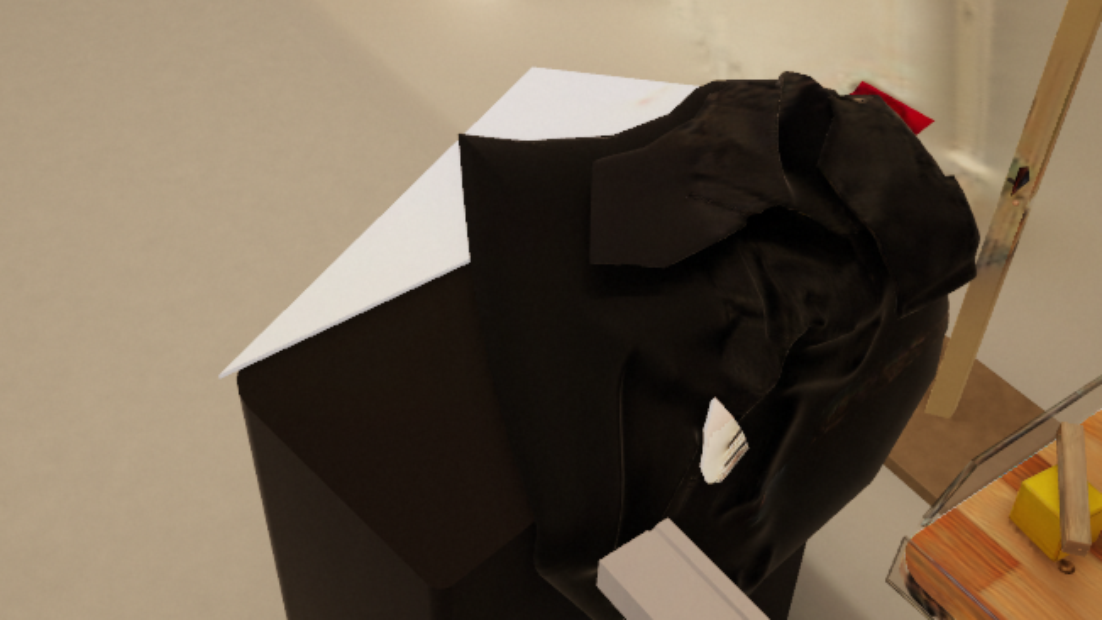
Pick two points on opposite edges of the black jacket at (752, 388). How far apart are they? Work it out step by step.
True span ≈ 34.9 cm
Edges: (690, 93), (788, 556)
Span in the image = √((788 - 690)² + (556 - 93)²) = 473 px
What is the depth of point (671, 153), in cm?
83.2
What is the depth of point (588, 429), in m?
0.691
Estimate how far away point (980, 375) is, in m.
1.372
